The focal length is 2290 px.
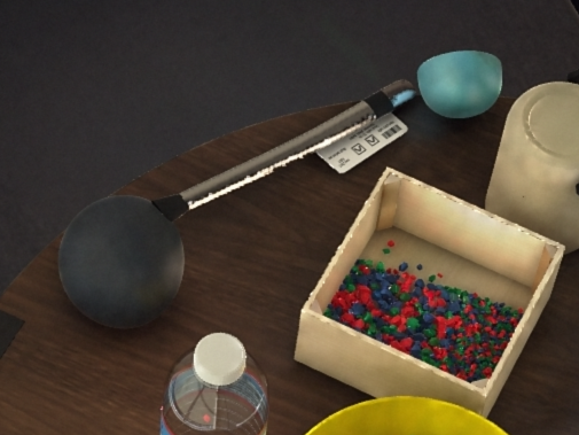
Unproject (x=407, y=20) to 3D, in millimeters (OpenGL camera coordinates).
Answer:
(130, 218, -2524)

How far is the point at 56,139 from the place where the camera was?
2395mm

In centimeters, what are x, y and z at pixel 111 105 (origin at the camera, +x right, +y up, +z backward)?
(-18.8, 11.9, -242.5)

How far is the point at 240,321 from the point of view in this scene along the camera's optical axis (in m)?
1.534

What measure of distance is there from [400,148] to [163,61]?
0.871 meters

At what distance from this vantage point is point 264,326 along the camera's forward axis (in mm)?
1533

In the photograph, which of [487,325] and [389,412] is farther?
[487,325]

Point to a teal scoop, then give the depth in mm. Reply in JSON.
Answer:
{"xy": [452, 85], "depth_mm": 1599}

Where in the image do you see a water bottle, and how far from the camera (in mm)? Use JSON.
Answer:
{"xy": [210, 424], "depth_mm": 1300}

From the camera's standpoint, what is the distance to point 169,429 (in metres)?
1.327

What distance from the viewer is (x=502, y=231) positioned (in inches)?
60.10

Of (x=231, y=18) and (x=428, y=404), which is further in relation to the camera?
(x=231, y=18)

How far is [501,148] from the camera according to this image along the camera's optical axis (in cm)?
154.0

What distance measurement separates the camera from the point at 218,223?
62.12 inches

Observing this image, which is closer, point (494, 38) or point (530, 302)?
point (530, 302)

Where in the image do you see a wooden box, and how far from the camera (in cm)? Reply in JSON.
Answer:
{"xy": [482, 257], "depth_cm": 156.0}

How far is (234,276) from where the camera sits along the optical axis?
1.554 m

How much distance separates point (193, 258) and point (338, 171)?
122 mm

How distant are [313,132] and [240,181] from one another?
0.079 meters

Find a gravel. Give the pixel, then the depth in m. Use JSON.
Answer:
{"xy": [453, 302], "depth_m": 1.544}

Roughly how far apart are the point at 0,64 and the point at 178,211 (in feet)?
3.194

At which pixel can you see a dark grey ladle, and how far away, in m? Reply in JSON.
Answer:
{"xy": [102, 276], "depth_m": 1.478}
